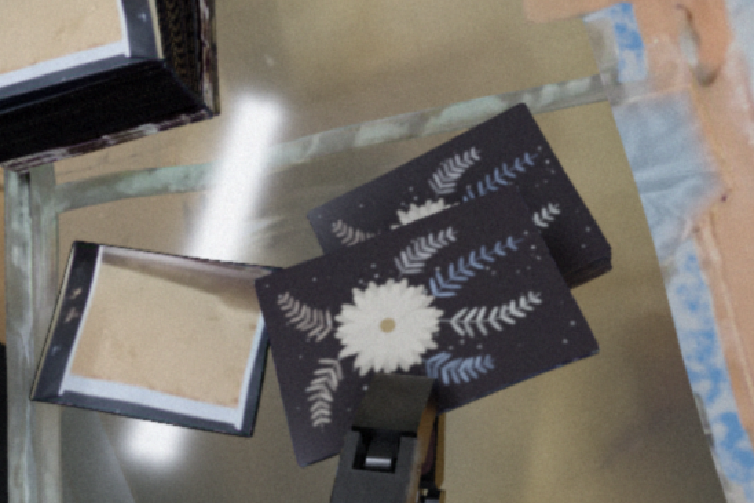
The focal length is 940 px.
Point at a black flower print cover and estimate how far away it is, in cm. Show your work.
Pixel: (504, 295)
Edge pixels: (276, 374), (558, 268)
Apparent size = √((558 − 276)² + (374 − 268)²) = 301 px
Actual size ≈ 17.2 cm
Depth = focal length × actual size ÷ apparent size = 940 × 17.2 ÷ 301 = 53.7 cm
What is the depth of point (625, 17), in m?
0.721
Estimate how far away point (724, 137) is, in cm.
67.8
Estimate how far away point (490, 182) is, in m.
0.643
